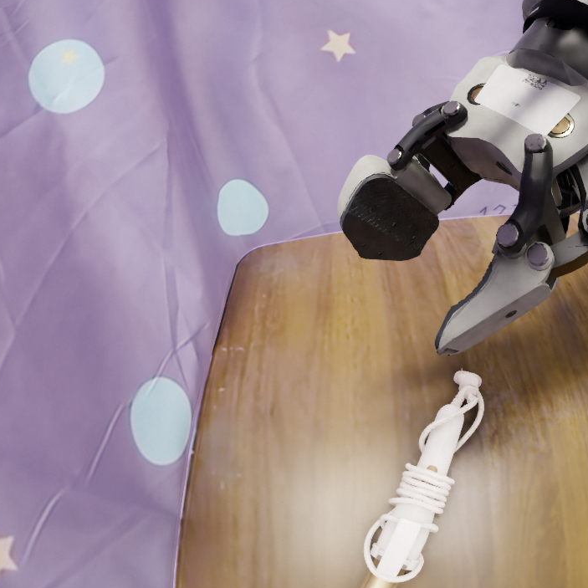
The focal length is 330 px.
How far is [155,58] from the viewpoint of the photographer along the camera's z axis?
0.784 ft

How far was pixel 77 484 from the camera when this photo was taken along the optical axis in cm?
16.1

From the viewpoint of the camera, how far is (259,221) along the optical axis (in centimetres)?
46.8

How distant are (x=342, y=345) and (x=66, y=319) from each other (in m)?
0.260

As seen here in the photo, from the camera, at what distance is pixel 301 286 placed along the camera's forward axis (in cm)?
41.0

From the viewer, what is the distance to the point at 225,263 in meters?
0.461

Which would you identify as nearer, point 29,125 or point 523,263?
point 523,263

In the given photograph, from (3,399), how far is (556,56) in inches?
12.15

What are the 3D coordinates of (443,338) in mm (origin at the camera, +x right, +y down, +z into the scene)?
(53, 15, 106)

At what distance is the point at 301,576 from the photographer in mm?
193

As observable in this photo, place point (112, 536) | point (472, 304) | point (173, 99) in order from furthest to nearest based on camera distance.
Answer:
point (173, 99)
point (112, 536)
point (472, 304)

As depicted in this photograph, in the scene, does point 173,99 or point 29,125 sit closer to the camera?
point 29,125

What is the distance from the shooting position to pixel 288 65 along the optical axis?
287 mm

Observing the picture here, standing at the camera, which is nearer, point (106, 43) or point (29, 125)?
point (29, 125)

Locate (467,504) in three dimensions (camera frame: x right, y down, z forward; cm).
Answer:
(13.5, 16.6, 19.3)

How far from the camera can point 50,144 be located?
0.638ft

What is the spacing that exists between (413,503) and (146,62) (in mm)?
425

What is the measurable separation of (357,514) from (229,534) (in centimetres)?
11.8

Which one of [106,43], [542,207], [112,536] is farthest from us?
[106,43]

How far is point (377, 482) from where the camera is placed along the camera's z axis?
232 millimetres

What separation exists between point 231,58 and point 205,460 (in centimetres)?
42.2

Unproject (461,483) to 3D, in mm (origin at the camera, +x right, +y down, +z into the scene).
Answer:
(134, 152, 207)

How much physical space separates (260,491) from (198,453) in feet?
0.267
